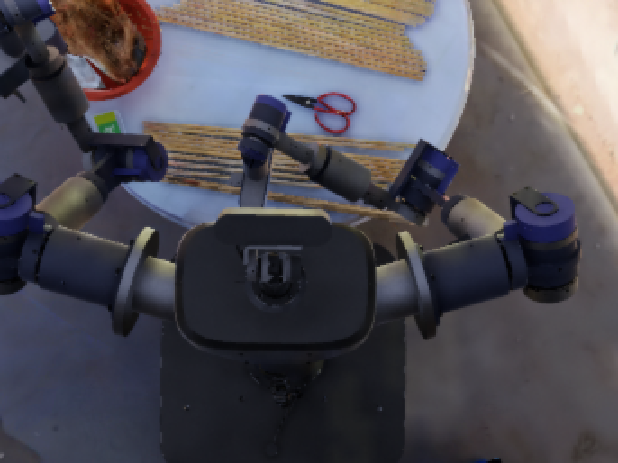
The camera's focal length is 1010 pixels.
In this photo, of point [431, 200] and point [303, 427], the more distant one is point [303, 427].
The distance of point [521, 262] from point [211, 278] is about 0.5 meters.
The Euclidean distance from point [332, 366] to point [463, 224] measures 0.7 meters.
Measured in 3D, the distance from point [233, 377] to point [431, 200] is 0.7 meters.
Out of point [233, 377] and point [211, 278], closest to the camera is point [211, 278].
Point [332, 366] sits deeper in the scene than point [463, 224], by 0.6 meters.
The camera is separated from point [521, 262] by 1.6 meters.
